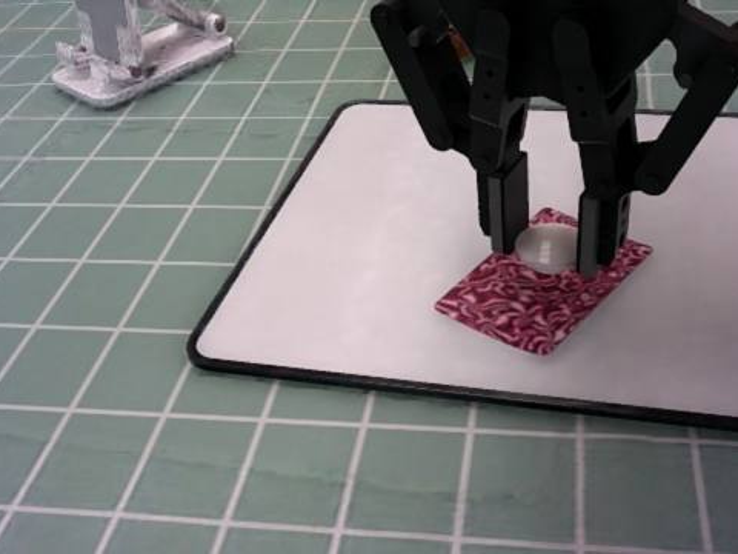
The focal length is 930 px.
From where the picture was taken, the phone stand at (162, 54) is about 60.4 cm away.
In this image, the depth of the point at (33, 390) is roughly 37.5 cm.
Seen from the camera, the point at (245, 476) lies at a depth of 32.6 cm.
